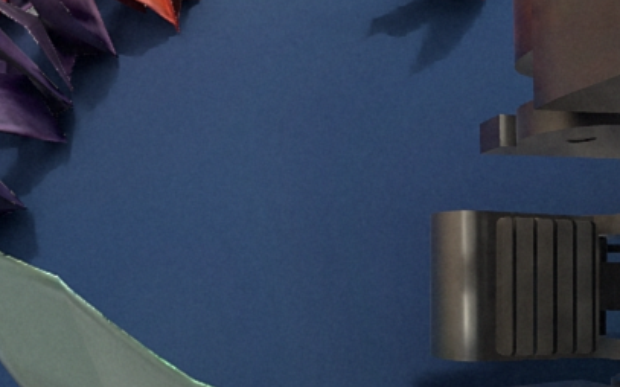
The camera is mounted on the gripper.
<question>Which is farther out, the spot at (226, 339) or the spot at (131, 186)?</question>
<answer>the spot at (131, 186)</answer>
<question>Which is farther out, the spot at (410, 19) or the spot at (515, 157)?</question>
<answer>the spot at (410, 19)</answer>
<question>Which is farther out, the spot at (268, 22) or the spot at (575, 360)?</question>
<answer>the spot at (268, 22)</answer>
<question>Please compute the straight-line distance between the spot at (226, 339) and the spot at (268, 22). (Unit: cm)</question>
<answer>about 12.5 cm</answer>
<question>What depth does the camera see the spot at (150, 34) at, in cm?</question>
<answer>about 24.9 cm</answer>
